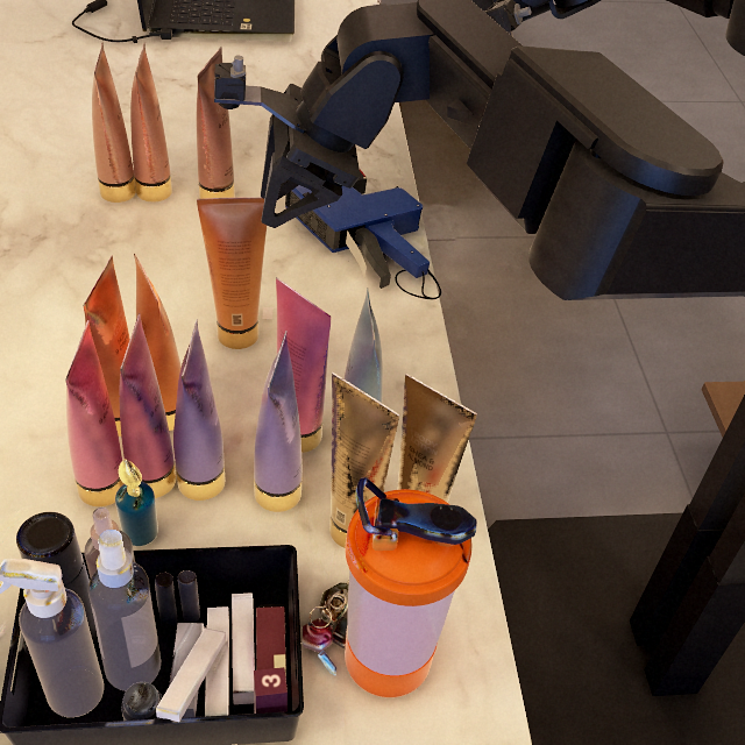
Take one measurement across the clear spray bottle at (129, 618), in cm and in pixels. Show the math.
Real span ≈ 4.5 cm
Edge pixels: (95, 626), (153, 613)
Apparent span = sqrt((153 - 95)^2 + (626 - 613)^2) = 59 px
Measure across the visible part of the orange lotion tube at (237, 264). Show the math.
Real span ≈ 5.9 cm
Edge pixels: (208, 267), (262, 262)
Apparent span = sqrt((262 - 208)^2 + (267 - 262)^2) = 54 px
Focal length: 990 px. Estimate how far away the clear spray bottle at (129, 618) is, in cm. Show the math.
Distance = focal length * real span / apparent span = 990 * 4.5 / 59 = 75.5 cm
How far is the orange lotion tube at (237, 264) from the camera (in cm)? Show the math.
Distance = focal length * real span / apparent span = 990 * 5.9 / 54 = 108.2 cm
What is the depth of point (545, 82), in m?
0.646
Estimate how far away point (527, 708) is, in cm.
165.8
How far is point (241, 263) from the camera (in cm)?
106.1
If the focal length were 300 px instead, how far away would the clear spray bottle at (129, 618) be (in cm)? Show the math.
Distance = focal length * real span / apparent span = 300 * 4.5 / 59 = 22.9 cm
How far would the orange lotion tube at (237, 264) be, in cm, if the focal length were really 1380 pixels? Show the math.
Distance = focal length * real span / apparent span = 1380 * 5.9 / 54 = 150.8 cm
